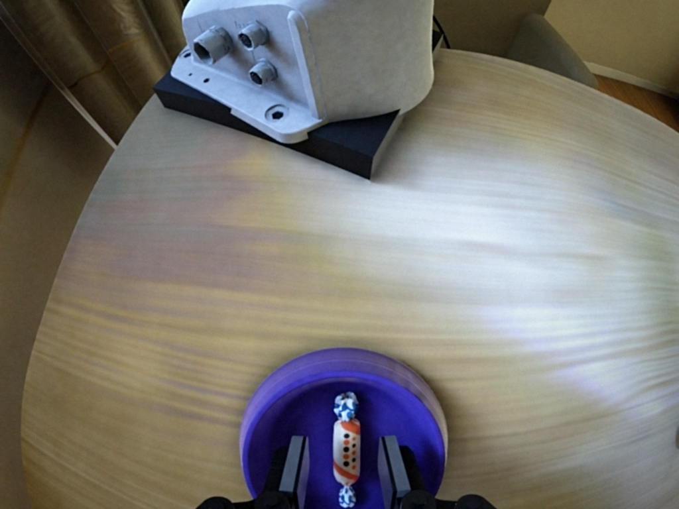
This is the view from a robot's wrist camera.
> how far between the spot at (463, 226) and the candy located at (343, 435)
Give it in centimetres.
15.0
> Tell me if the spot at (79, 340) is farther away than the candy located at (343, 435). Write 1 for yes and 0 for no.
1
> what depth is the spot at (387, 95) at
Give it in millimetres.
183
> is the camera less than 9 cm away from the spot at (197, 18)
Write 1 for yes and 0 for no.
0
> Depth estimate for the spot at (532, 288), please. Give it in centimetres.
18.6
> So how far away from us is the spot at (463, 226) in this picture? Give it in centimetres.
20.0
